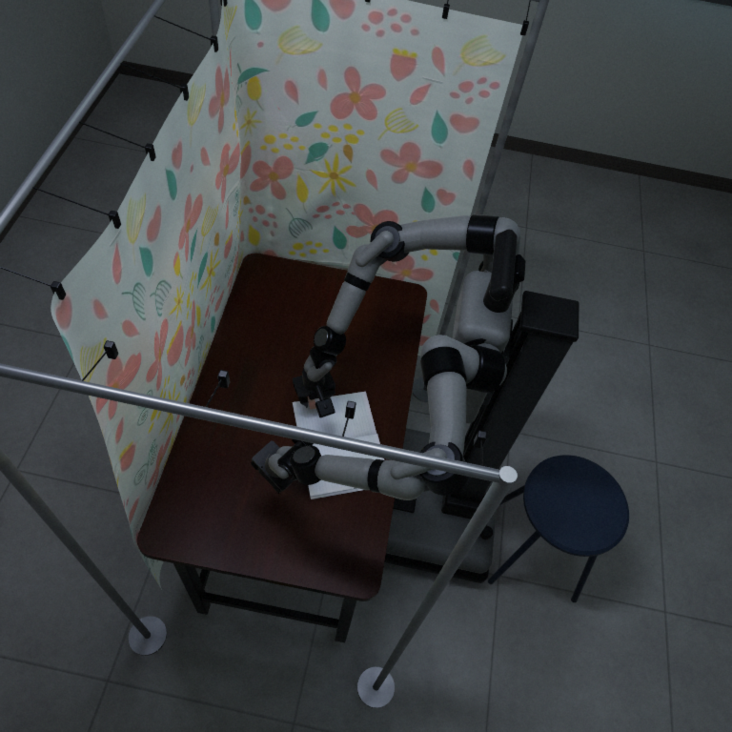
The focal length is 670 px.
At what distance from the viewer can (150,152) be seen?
3.698ft

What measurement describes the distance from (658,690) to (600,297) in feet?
5.59

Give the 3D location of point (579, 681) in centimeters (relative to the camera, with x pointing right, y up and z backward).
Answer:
(71.1, -104.9, -222.8)

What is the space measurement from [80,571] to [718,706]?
2183 mm

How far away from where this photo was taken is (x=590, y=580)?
2421 millimetres

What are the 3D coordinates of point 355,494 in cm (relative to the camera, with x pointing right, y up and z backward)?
(-2.6, -33.2, -173.8)

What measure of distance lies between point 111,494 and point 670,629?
2.05m

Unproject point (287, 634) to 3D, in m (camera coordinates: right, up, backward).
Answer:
(-0.262, -0.893, -2.232)

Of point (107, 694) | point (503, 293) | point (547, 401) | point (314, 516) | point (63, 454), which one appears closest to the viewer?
point (503, 293)

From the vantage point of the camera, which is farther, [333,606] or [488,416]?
[333,606]

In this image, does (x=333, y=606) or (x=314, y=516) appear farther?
(x=333, y=606)

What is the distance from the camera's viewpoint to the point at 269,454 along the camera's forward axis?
148.4 cm

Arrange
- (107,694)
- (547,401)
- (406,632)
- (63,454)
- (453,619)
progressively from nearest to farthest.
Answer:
1. (406,632)
2. (107,694)
3. (453,619)
4. (63,454)
5. (547,401)

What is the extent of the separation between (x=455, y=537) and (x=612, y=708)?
744 millimetres

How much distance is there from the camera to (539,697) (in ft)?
7.19

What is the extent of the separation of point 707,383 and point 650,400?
304 millimetres

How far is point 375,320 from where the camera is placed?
2058 millimetres

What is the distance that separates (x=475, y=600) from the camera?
7.696ft

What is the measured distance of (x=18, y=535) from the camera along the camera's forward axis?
233.7 centimetres

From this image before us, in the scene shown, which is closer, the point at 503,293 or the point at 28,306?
the point at 503,293

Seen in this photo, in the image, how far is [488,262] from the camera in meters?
1.56

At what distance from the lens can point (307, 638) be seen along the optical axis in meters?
2.23

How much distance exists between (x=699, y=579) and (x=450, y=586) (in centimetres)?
92.9
